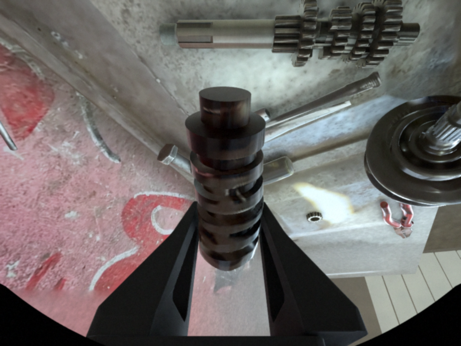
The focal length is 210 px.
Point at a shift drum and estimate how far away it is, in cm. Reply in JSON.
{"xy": [233, 183], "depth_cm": 9.4}
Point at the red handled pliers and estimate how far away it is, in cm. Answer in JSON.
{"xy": [406, 209], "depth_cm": 42.5}
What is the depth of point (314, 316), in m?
0.064
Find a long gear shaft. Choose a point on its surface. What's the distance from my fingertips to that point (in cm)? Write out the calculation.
Where the fingertips would meet: pixel (229, 207), depth ≈ 13.9 cm
Long gear shaft: pixel (344, 35), depth ≈ 16.1 cm
Ahead = object depth - fingertip depth = 16.1 - 13.9 = 2.2 cm
Right of the fingertips ≈ 8.8 cm
Down from the fingertips ≈ -12.7 cm
Distance = √(ahead² + right² + down²) = √(2.2² + 8.8² + (-12.7)²) = 15.6 cm
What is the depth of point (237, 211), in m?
0.104
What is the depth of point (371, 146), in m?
0.247
